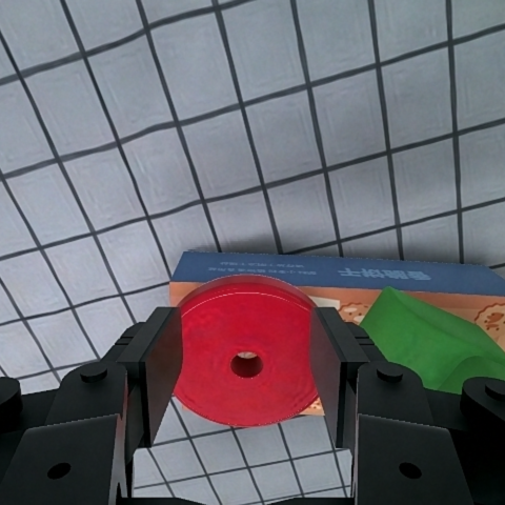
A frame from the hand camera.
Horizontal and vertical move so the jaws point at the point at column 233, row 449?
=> left: 0.6 inches / down: 7.1 inches
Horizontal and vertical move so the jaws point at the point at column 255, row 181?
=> right: 0.1 inches / up: 1.8 inches
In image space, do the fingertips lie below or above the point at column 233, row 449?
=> above
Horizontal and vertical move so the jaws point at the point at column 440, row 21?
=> right: 3.9 inches / up: 5.0 inches
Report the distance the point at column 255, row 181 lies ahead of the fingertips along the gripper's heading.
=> around 4.8 inches
